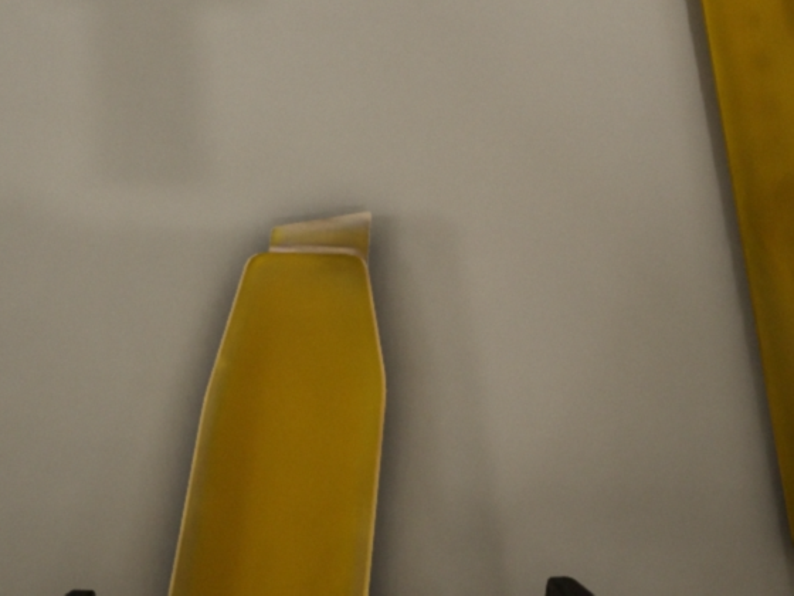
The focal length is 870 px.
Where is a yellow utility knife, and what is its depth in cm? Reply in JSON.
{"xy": [322, 434], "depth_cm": 15.3}
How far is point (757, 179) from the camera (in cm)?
18.0
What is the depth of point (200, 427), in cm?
15.4
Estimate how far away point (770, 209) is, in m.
0.178
